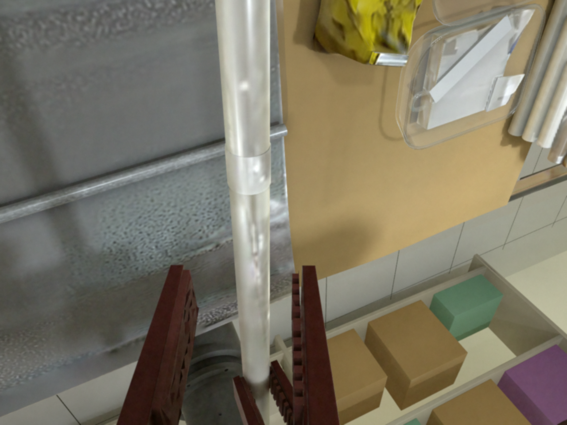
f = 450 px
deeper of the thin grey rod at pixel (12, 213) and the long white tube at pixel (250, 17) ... The thin grey rod.
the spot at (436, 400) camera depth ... 186.3 cm.
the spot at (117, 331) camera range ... 40.5 cm.
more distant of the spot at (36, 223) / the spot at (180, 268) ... The spot at (36, 223).
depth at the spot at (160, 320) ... 11.9 cm.
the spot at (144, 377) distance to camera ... 10.7 cm.
